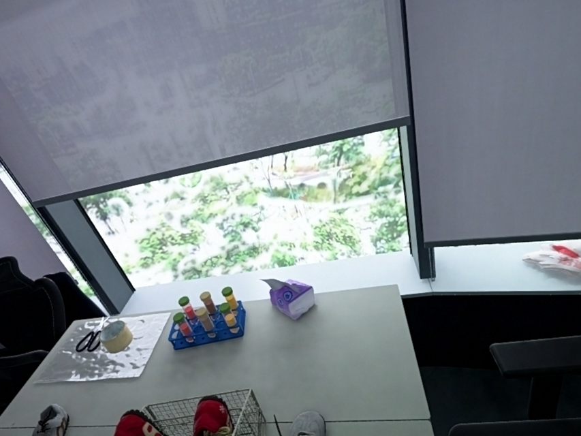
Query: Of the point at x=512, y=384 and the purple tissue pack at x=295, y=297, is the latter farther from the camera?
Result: no
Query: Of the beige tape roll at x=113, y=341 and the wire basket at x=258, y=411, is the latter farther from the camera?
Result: no
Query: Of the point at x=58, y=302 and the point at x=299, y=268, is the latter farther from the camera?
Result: yes
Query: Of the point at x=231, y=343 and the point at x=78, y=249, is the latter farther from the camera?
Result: yes
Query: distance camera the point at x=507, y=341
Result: Looks like 1.5 m.
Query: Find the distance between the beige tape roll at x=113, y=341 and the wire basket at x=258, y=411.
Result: About 0.6 m.
